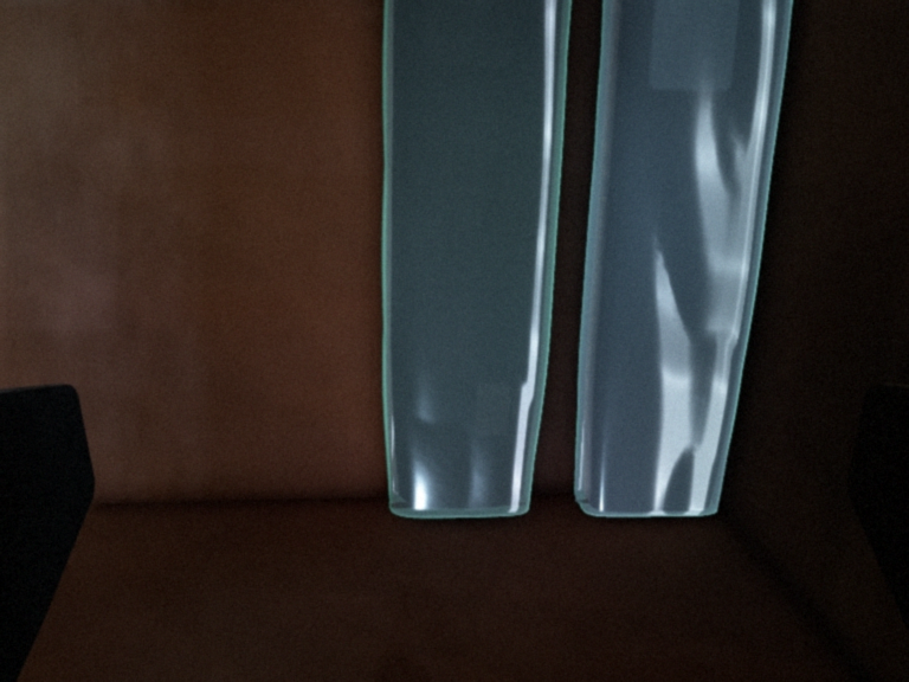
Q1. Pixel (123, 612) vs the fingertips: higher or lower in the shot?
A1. lower

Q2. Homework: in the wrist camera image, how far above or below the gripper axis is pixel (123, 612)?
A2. 11.5 centimetres down

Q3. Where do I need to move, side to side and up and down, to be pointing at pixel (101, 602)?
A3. 10.7 centimetres to the left, 11.5 centimetres down

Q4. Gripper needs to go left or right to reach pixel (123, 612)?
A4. left

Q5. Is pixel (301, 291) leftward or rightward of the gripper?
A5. left

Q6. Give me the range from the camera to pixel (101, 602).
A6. 23.6 centimetres

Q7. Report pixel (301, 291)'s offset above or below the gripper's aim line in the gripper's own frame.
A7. 4.4 centimetres down

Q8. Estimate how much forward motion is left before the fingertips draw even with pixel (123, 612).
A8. 10.3 centimetres

